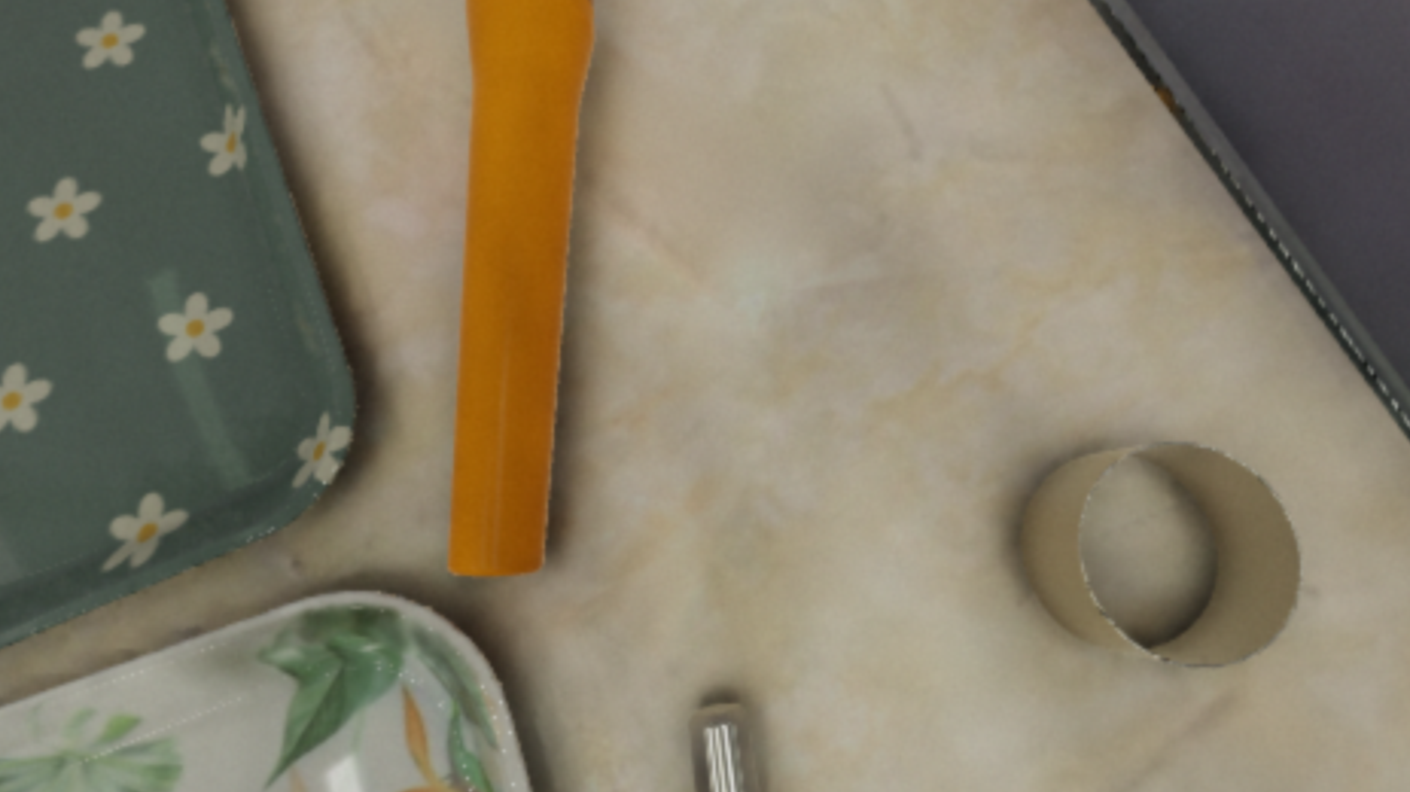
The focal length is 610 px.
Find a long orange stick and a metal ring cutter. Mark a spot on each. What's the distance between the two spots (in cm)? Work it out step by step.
Long orange stick: at (510, 488), depth ~ 19.3 cm
Metal ring cutter: at (1244, 562), depth ~ 20.4 cm
Gap across the image ~ 24.3 cm
Depth gap = 20.4 - 19.3 = 1.1 cm
Straight-line distance = sqrt(gap across the image**2 + depth gap**2) = sqrt(24.3**2 + 1.1**2) = 24.3 cm
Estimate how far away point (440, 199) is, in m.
0.242
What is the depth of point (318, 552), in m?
0.218
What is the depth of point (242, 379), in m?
0.225
